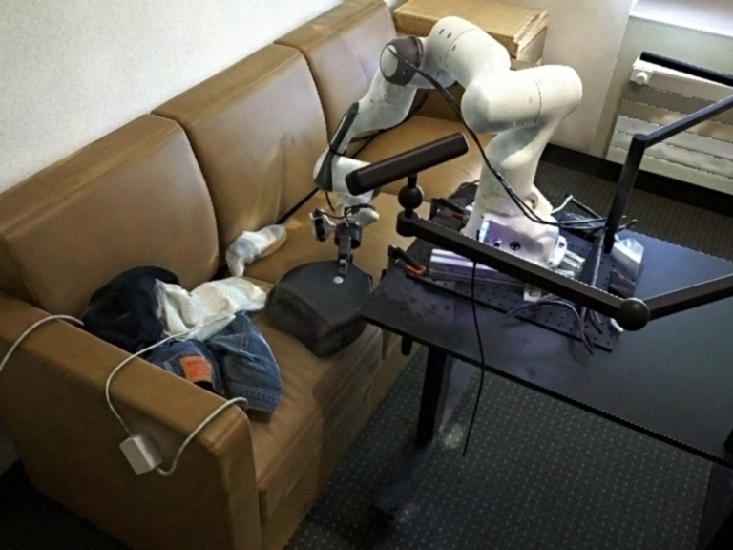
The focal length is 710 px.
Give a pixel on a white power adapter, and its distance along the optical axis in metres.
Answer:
[136,456], 1.369 metres

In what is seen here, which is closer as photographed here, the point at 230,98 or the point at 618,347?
the point at 618,347

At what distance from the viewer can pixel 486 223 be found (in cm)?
151.1

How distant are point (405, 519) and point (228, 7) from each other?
5.060 feet

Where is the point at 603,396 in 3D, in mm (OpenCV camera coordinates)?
(445, 229, 1352)

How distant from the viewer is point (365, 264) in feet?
6.69

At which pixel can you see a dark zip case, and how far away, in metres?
(317,302), 1.773 metres

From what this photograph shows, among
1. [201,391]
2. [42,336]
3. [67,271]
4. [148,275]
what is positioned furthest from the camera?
[148,275]

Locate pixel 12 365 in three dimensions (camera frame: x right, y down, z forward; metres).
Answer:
(-0.757, 0.193, 1.508)

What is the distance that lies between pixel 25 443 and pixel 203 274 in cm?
62.7

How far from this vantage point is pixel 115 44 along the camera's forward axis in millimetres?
1730

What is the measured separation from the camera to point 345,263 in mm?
1850

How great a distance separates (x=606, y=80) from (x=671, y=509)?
1.89 m

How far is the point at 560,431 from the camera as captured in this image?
7.330 feet

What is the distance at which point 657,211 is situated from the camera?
3216mm

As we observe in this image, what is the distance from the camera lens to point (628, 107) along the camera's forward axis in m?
3.04

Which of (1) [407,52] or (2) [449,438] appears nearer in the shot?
(1) [407,52]

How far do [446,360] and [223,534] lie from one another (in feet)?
2.35

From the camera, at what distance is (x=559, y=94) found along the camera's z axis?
136.7 centimetres
